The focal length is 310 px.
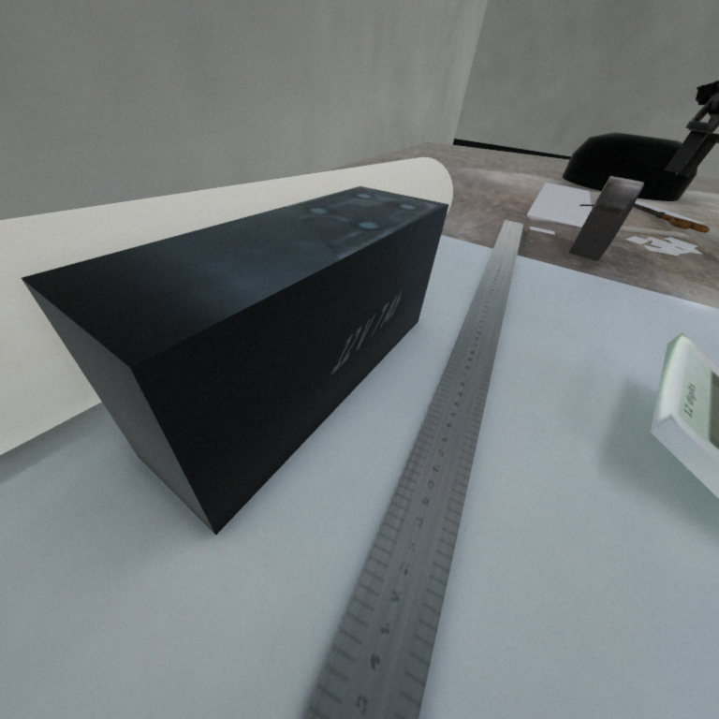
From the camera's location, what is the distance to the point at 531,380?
0.226m

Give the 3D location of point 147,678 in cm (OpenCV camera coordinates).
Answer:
(-6.7, 10.0, 9.8)

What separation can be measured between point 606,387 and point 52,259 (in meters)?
0.327

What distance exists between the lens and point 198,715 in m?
0.093

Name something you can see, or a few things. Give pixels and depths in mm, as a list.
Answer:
- black battery (177, 369): 79 mm
- grey octagonal block (612, 216): 382 mm
- long steel ruler (380, 629): 109 mm
- scissors (669, 218): 674 mm

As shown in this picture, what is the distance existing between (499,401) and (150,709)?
208mm

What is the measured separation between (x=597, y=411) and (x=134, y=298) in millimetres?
259

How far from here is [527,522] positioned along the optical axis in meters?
0.147

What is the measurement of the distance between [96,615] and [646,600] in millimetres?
210

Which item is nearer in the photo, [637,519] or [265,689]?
[265,689]

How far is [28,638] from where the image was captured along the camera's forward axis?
0.335 feet

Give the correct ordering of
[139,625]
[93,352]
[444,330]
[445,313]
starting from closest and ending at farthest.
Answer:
[93,352]
[139,625]
[444,330]
[445,313]

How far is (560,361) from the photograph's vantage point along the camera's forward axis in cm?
24.7

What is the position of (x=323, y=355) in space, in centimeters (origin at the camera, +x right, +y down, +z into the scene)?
(-1.7, -0.2, 14.4)

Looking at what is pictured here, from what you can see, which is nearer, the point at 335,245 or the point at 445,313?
the point at 335,245

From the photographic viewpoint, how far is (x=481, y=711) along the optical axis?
10.0cm

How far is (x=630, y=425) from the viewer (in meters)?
0.202

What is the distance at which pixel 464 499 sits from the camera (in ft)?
0.489
